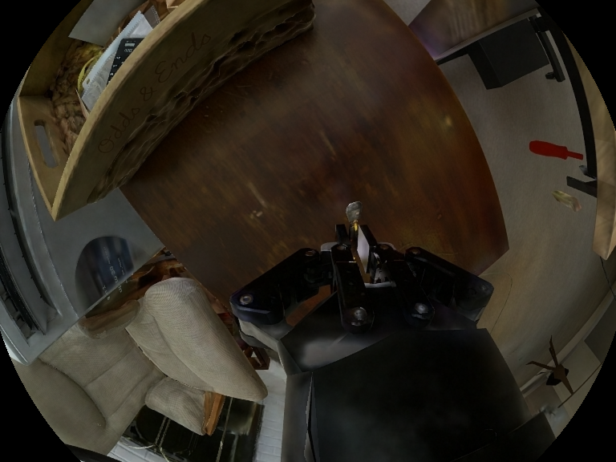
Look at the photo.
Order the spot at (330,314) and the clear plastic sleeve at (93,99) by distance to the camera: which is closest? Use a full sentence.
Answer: Between the spot at (330,314) and the clear plastic sleeve at (93,99), the one more in the foreground is the spot at (330,314).
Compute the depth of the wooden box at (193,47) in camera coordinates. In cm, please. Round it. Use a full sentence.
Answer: The camera sees the wooden box at (193,47) at a depth of 9 centimetres.
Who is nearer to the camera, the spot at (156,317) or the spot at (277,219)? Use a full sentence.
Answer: The nearer to the camera, of the spot at (156,317) and the spot at (277,219), is the spot at (277,219).
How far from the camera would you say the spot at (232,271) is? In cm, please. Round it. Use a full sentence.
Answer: In camera coordinates, the spot at (232,271) has a depth of 26 centimetres.
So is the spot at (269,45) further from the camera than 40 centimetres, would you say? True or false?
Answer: false
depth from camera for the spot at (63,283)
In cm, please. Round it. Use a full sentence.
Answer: Measured from the camera, the spot at (63,283) is 22 centimetres away.
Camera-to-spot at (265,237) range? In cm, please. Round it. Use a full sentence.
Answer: Relative to the camera, the spot at (265,237) sits at a depth of 24 centimetres.
